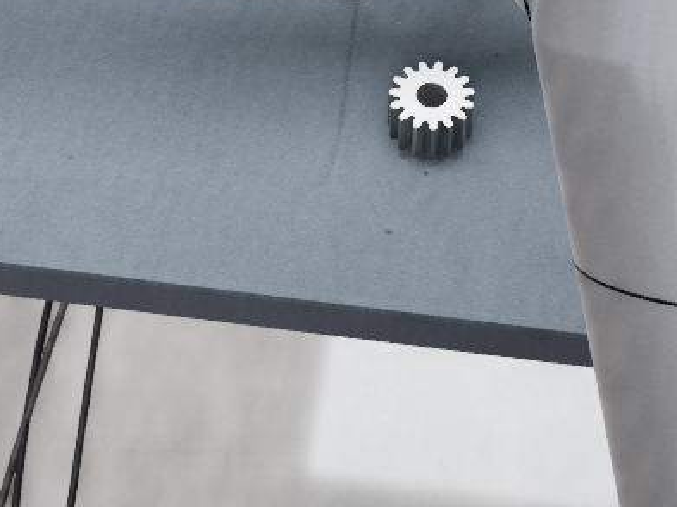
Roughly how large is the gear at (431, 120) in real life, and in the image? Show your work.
Physical span: about 4.5 cm
Edges: (431, 68), (431, 160)
Span in the image = 160 - 68 = 92 px
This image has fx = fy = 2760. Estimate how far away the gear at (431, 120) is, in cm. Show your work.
Depth = focal length * physical span / span in the image = 2760 * 4.5 / 92 = 135.0 cm
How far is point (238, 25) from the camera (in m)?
1.41
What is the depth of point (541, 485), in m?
2.26
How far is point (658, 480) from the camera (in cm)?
83.2
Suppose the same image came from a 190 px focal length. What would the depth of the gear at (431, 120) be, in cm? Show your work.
Depth = focal length * physical span / span in the image = 190 * 4.5 / 92 = 9.3 cm
